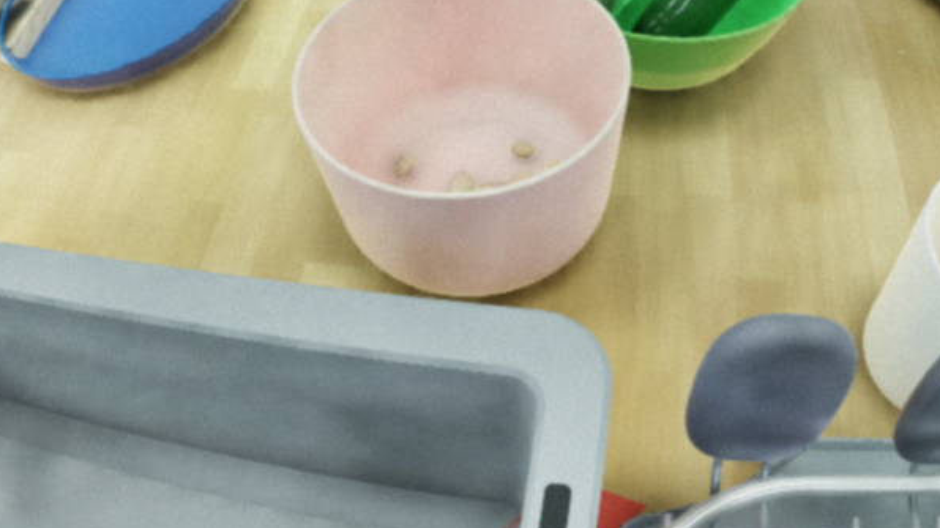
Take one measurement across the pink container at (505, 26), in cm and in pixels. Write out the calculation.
True size ≈ 12.6 cm
Edges: (292, 78), (615, 165)
Size in pixels = sqrt((615 - 292)^2 + (165 - 78)^2) = 335 px
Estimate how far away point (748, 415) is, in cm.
17.6
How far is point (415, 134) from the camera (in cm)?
38.5
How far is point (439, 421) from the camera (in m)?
0.215
